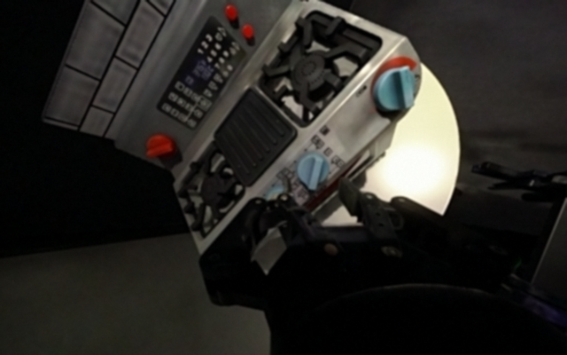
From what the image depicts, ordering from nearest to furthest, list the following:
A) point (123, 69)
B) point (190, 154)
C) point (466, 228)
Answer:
point (466, 228) < point (123, 69) < point (190, 154)

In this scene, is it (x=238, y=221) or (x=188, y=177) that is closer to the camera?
(x=238, y=221)

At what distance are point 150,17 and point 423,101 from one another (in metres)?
0.602

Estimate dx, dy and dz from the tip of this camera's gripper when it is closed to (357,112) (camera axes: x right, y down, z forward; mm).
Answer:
(51, -82, 19)

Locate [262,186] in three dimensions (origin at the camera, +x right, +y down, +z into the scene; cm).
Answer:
(-2.7, 1.2, 22.0)

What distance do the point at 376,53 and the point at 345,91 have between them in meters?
0.046

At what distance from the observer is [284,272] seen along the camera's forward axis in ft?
0.227

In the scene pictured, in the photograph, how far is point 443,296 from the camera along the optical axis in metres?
0.033

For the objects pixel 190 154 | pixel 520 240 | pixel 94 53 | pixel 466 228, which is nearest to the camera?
pixel 466 228

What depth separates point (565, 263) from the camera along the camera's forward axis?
28.7 centimetres

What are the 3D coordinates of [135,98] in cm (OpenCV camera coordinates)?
(-23.0, -12.2, 26.0)

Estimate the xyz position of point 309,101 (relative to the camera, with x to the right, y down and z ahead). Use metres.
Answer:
(0.030, -0.088, 0.194)

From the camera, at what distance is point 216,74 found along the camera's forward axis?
262mm

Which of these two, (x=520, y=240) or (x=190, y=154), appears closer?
(x=190, y=154)

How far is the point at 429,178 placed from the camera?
0.425m

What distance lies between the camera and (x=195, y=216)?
286mm

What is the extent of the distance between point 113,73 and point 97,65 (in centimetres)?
1.6

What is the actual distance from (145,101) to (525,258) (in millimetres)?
952

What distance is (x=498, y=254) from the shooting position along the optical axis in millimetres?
72

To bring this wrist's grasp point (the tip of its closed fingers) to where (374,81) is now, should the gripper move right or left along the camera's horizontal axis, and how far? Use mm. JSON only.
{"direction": "right", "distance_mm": 64}

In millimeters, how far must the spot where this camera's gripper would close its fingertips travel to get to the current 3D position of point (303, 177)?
37

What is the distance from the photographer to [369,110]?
0.189 meters

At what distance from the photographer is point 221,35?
0.781 ft

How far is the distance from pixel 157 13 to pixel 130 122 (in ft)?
0.511

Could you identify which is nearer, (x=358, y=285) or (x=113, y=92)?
(x=358, y=285)

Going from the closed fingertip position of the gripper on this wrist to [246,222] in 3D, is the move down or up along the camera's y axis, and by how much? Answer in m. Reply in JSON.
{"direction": "down", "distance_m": 0.018}

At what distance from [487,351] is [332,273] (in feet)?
0.146
